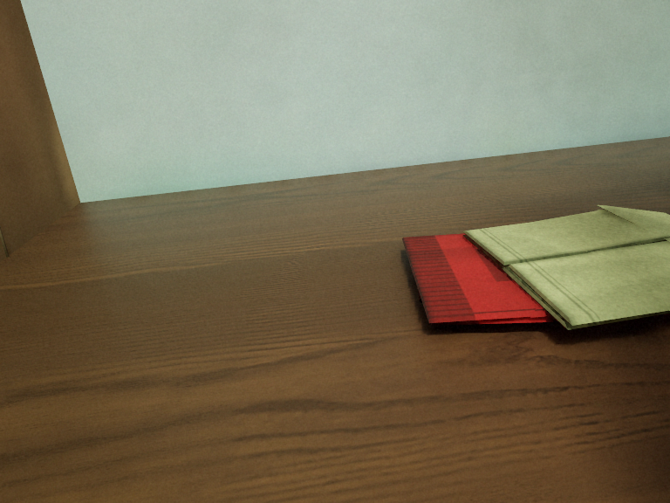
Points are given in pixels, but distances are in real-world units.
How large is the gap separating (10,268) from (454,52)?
705 mm

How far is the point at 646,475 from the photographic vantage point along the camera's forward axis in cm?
21.9

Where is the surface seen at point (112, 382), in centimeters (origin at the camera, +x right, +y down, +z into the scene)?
(-14.9, 8.8, 32.0)

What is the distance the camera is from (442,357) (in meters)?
0.32

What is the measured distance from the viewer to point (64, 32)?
0.70m

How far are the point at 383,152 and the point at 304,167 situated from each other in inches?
5.54

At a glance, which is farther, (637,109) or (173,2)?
(637,109)

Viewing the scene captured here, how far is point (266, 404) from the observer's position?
28.6 cm

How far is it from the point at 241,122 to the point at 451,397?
625mm

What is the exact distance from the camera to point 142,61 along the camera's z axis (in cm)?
73.0

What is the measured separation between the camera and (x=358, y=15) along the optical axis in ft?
2.44

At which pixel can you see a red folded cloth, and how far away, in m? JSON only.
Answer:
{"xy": [473, 288], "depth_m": 0.363}

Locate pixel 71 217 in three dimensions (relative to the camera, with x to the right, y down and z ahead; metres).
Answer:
(-0.395, -0.052, 0.715)

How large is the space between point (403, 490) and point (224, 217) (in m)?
0.49

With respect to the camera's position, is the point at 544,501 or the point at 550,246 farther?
the point at 550,246

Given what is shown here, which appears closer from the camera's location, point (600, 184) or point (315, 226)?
point (315, 226)

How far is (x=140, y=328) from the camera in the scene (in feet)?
1.26

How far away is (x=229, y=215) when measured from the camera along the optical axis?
655 mm
